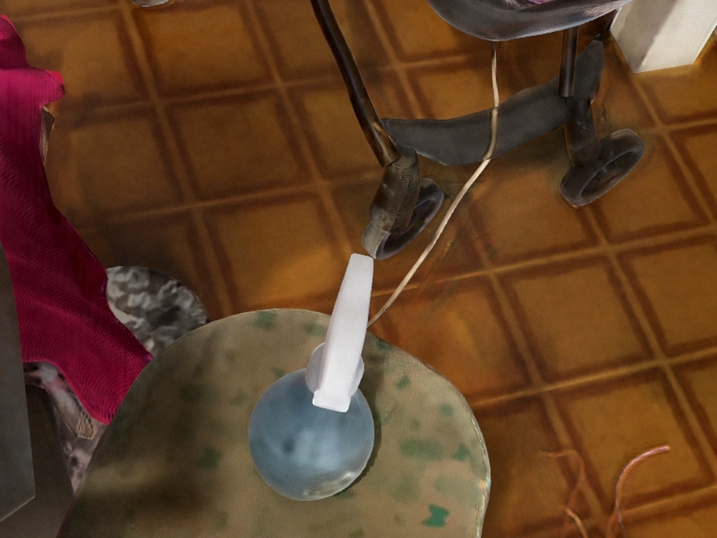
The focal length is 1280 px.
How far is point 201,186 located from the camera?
192.0cm

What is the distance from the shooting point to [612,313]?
6.359 feet

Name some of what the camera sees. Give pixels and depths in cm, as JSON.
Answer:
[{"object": "blue spray bottle", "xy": [302, 439], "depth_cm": 77.7}, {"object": "black baby stroller", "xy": [389, 218], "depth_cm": 176.3}]

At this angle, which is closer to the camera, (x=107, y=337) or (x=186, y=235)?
(x=107, y=337)

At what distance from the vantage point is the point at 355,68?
5.422 ft

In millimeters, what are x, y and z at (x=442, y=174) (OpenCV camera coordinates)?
(133, -150, 2018)

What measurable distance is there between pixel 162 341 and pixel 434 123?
47.2 centimetres

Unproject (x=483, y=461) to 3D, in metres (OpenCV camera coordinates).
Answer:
(0.087, 0.135, 0.894)

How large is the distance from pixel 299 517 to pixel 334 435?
95 mm

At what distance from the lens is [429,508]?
2.834 feet

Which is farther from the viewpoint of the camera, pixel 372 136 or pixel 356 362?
pixel 372 136

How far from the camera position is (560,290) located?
1.94 meters

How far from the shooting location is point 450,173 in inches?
79.61

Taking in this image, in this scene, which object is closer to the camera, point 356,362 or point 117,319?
point 356,362

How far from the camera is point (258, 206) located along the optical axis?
1.92 m

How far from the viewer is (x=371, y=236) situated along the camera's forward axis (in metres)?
1.82

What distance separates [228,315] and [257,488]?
974 millimetres

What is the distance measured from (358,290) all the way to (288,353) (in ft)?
0.60
